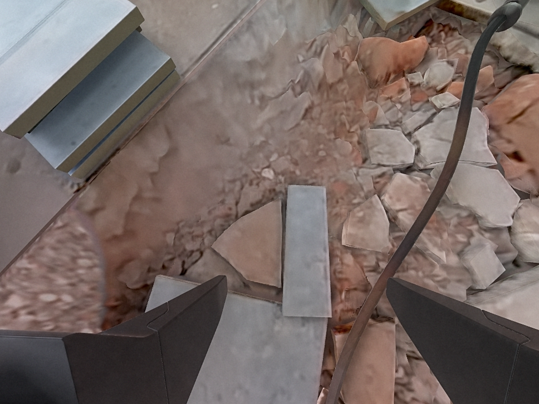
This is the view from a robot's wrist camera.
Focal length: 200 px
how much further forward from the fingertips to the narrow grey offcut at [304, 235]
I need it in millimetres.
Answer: 50mm
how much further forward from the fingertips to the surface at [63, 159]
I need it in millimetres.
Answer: 19mm
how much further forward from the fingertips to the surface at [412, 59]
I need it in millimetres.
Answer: 125mm
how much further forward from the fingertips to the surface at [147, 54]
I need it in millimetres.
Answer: 44mm
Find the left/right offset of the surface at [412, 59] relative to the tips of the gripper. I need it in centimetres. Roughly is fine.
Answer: 11cm to the right
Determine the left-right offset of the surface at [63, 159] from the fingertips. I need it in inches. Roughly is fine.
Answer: 6in to the left
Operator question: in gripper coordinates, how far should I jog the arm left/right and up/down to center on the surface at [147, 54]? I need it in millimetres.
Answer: 100mm to the left, 134mm up
